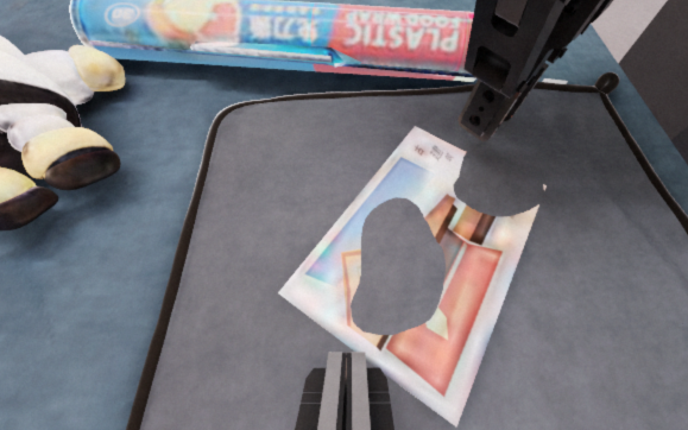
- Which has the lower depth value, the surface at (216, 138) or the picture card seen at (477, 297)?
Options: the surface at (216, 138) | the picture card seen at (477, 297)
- the picture card seen at (477, 297)
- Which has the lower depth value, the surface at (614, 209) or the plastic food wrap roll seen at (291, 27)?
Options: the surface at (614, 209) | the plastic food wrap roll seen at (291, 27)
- the surface at (614, 209)
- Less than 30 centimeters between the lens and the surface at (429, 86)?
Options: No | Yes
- Yes
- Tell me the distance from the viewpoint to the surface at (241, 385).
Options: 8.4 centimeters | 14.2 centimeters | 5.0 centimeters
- 14.2 centimeters
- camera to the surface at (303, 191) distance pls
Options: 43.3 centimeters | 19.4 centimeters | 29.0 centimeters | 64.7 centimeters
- 19.4 centimeters
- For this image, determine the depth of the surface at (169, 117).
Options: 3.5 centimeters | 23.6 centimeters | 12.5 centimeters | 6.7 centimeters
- 23.6 centimeters
